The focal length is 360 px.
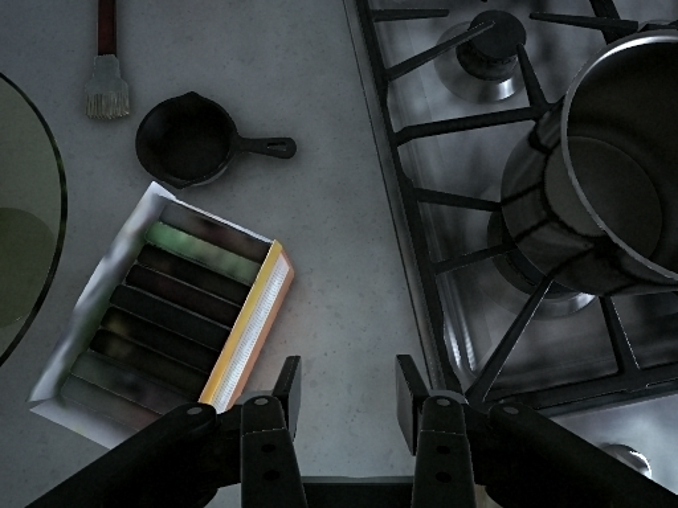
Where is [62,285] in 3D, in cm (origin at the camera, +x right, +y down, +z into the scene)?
(-25.5, 2.9, 33.5)

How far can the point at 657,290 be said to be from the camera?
0.786ft

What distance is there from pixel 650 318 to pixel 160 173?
51.5 centimetres

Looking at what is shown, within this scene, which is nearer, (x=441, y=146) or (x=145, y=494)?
(x=145, y=494)

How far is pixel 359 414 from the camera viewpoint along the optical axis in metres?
0.32

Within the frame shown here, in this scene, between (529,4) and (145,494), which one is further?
(529,4)

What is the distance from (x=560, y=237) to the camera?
245 millimetres

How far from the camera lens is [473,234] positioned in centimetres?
38.7

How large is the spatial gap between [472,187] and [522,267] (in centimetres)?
10.8

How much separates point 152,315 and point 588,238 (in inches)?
10.57

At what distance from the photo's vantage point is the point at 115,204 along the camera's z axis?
35.3 cm

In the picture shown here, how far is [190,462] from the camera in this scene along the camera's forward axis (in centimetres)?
10.0

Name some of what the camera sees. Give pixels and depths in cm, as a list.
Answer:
- small black pan (199, 126): 37.0 cm
- box packet (93, 372): 20.6 cm

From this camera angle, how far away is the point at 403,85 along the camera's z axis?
1.394ft

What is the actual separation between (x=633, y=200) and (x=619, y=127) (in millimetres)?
67

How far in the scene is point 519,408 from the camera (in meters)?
0.11

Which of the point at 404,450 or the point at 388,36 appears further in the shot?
the point at 388,36

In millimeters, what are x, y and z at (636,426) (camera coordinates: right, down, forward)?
(247, 144, 302)
